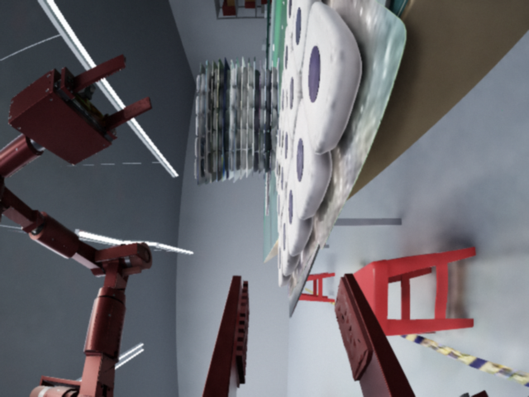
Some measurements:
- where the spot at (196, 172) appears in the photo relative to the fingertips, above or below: above
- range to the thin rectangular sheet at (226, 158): 49 centimeters
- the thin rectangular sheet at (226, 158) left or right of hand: left
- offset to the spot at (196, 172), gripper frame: 14 centimeters left, 4 centimeters down, 37 centimeters forward
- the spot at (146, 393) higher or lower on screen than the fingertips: lower
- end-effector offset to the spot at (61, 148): 32 centimeters left, 4 centimeters up, 23 centimeters forward
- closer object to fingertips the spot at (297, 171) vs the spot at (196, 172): the spot at (297, 171)
